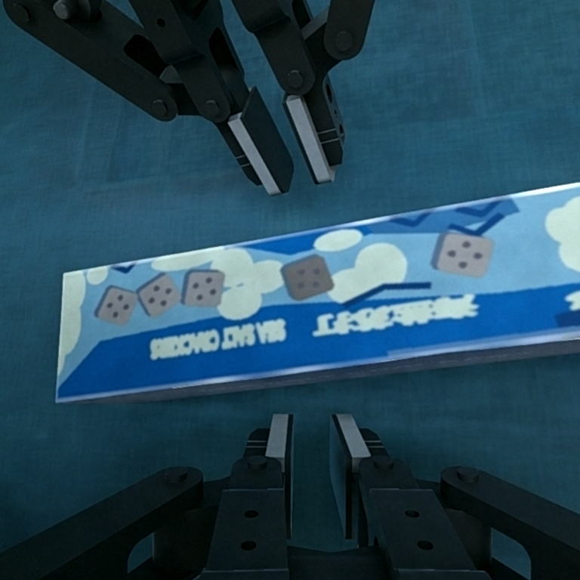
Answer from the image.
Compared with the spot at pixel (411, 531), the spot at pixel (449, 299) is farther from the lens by 0.064 metres.
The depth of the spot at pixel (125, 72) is 0.154 metres.
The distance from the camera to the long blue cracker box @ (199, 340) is 0.156 metres.
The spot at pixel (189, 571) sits 0.103 metres from the camera.
